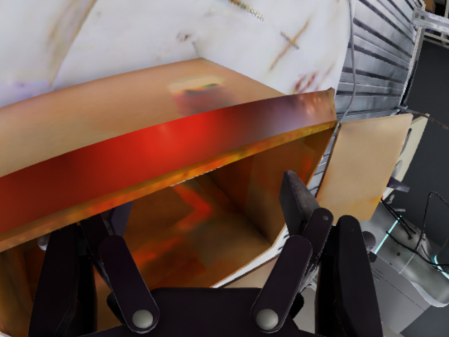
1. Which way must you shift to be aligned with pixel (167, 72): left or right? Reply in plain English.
Horizontally, pixel (167, 72) is offset from the gripper to the left.
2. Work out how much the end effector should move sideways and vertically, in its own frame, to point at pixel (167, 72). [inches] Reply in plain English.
The sideways and vertical offset from the gripper's axis to pixel (167, 72) is 1.1 in left and 1.6 in up.
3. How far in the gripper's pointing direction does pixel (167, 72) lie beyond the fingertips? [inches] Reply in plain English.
In the pointing direction, the distance still to close between the jaws and pixel (167, 72) is 2.6 in.
